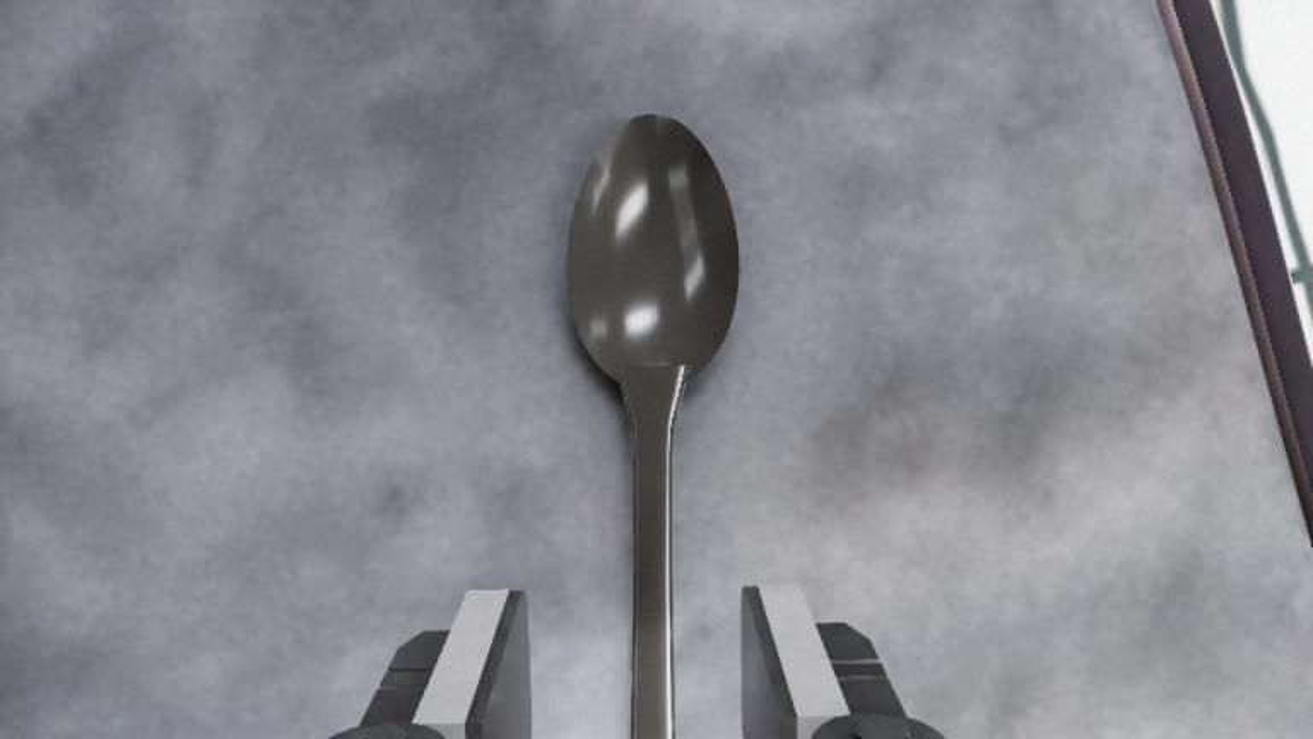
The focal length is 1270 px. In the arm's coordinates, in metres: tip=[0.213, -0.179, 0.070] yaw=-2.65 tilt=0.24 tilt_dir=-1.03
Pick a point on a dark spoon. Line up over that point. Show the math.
Dark spoon: pixel (679, 238)
Where the gripper would land: (639, 631)
Gap right in the image ≈ 0.006 m
Gap up in the image ≈ 0.058 m
Image right, in the arm's axes = (cos(yaw), sin(yaw)) = (cos(-2.65), sin(-2.65)) = (-0.882, -0.472)
Image up, in the arm's axes = (-sin(yaw), cos(yaw)) = (0.472, -0.882)
Move = gap right × image right + gap up × image up = 0.006 × (-0.882, -0.472) + 0.058 × (0.472, -0.882) = (0.022, -0.054) m
New position = tip + move = (0.213, -0.179) + (0.022, -0.054) = (0.235, -0.233) m
Distance to move = √(0.022² + (-0.054)²) = 0.058 m
Lined up before the move (within 0.02 m)? 0.058 ≥ 0.02, so no
